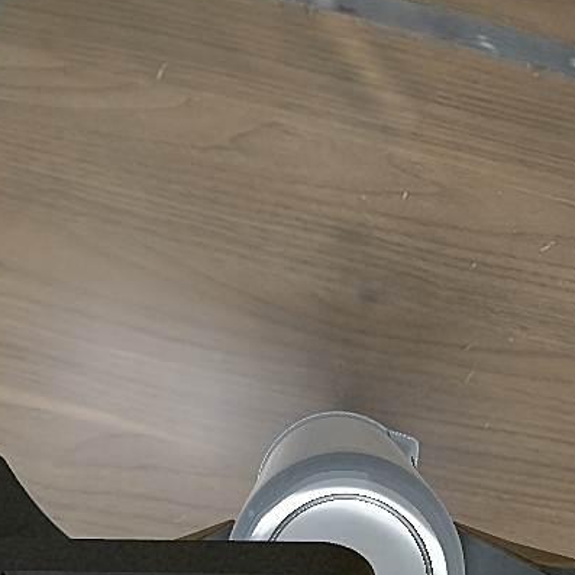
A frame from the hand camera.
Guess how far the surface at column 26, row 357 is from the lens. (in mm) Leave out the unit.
246

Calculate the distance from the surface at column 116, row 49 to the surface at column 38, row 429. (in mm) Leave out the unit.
199

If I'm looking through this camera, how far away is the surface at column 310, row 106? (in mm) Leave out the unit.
257

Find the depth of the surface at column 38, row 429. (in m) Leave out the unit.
0.242

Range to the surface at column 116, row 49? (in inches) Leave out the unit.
10.3

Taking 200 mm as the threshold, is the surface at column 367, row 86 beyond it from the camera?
Yes.

